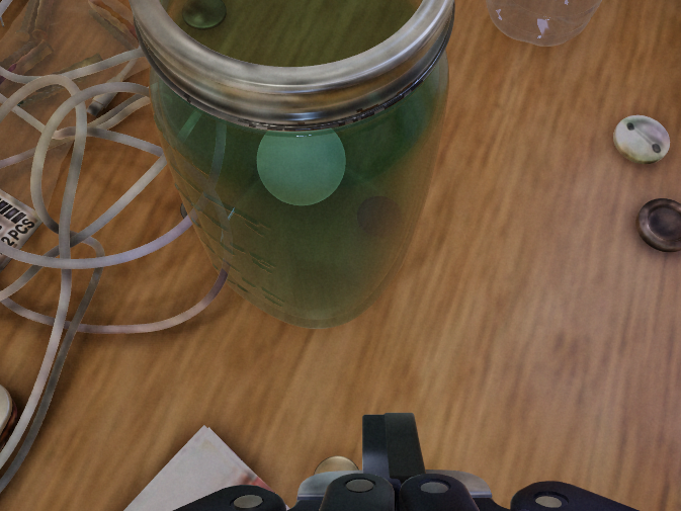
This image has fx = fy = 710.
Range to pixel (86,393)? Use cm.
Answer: That's 31 cm.
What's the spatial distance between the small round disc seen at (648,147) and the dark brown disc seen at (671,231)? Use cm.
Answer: Roughly 5 cm.
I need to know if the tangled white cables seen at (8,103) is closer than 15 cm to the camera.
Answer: No.
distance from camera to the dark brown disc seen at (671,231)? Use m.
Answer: Estimated at 0.33 m.
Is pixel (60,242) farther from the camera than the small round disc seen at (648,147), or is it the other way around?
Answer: I'd go with the small round disc seen at (648,147).
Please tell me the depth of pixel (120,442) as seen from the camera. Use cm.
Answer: Depth: 30 cm.
